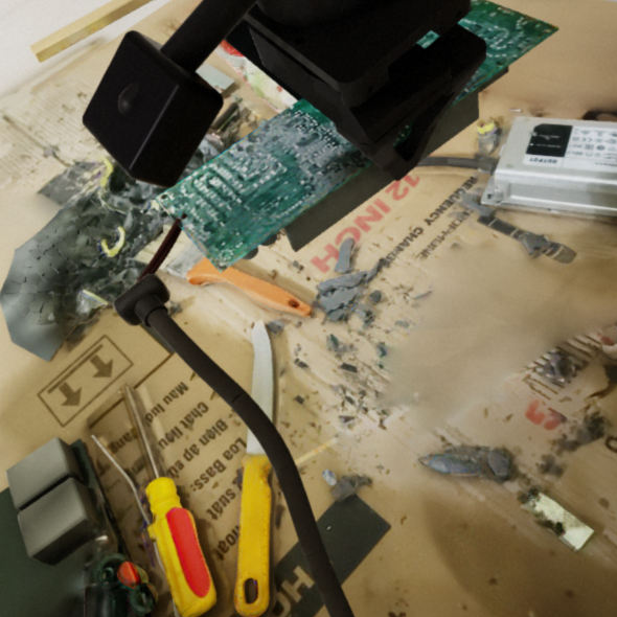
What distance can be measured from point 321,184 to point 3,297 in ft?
1.54

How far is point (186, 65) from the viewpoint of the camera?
8.47 inches

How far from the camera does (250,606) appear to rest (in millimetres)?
370

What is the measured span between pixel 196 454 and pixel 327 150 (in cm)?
26.3

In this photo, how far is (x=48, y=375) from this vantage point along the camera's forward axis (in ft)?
1.79

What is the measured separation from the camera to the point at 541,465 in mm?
384

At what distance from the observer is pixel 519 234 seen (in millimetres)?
501

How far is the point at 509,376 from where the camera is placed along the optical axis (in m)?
0.43

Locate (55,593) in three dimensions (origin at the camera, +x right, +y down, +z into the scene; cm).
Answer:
(-17.2, 19.4, 41.3)

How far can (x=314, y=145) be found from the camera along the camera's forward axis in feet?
1.00

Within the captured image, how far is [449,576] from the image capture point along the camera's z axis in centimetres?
36.0

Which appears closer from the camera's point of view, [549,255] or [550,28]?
[550,28]

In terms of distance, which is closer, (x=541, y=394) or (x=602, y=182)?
(x=541, y=394)

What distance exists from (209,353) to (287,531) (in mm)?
170

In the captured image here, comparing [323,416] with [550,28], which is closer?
[550,28]

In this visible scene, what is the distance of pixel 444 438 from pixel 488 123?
32.6 centimetres

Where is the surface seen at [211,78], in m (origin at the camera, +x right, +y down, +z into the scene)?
(-0.125, -0.297, 0.775)

